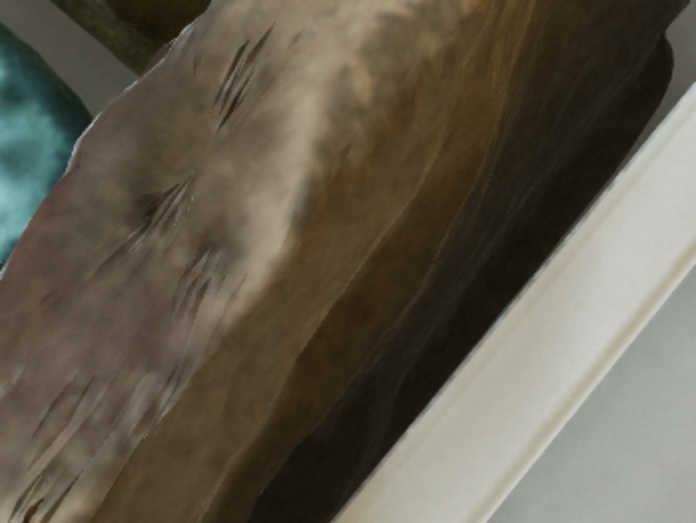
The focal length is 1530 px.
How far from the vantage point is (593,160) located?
21.6 cm

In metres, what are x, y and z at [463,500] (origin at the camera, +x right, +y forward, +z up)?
(0.011, 0.150, -0.024)

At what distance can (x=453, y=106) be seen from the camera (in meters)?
0.146

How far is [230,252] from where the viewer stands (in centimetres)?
13.2

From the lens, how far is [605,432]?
219 mm

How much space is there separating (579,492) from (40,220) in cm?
10.5

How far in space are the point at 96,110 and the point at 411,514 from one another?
0.105 meters

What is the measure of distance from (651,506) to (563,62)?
70 millimetres

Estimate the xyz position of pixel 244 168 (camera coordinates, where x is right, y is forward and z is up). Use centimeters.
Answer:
(-0.9, 13.3, 0.8)

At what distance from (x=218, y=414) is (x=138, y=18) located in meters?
0.086

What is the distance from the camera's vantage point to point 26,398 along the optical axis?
130mm

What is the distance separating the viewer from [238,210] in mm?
132

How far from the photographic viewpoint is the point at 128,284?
13.2cm

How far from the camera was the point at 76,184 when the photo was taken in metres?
0.136

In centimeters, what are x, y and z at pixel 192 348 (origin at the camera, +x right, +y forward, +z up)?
(-1.3, 13.0, -0.7)

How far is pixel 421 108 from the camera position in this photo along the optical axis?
0.452 feet
